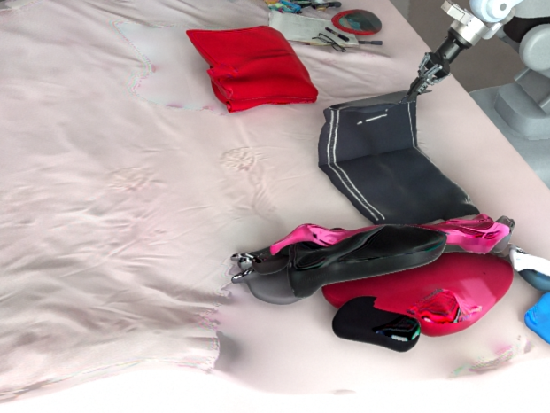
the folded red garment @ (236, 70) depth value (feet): 9.1
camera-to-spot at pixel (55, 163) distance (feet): 8.4
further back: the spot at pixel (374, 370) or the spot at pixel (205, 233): spot at pixel (205, 233)
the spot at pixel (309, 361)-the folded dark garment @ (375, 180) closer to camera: spot at pixel (309, 361)
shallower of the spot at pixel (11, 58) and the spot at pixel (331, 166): spot at pixel (331, 166)
